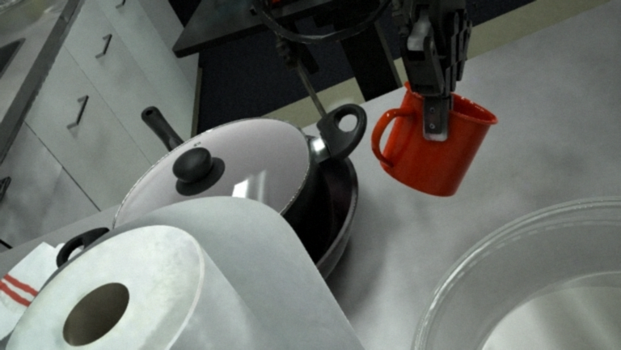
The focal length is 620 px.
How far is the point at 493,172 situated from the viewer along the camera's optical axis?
69.8 centimetres

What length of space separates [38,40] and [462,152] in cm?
172.5

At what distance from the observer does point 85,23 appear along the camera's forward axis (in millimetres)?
2203

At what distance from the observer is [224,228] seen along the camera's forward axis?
1.303ft

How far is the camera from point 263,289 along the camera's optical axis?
0.44 metres

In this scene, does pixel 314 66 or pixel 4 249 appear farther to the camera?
pixel 4 249

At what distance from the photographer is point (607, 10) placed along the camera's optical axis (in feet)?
2.76

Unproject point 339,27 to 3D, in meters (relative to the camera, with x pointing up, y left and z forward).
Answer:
(0.258, -0.050, 1.077)

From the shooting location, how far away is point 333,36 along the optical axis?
397mm

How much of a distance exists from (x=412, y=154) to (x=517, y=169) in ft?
0.65

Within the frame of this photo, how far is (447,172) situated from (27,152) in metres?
1.32

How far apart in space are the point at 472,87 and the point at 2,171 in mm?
1125

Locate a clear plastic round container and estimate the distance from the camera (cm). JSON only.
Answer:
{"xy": [438, 313], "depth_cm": 51.6}

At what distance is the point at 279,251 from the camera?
39.3 cm

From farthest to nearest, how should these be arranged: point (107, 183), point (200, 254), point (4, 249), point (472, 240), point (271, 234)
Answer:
1. point (107, 183)
2. point (4, 249)
3. point (472, 240)
4. point (271, 234)
5. point (200, 254)

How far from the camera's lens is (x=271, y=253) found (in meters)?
0.40

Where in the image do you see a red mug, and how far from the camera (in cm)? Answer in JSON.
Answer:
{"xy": [424, 164], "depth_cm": 54.7}

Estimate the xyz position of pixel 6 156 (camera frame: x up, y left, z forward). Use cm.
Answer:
(4.4, 73.0, 147.6)

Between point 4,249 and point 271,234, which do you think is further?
point 4,249
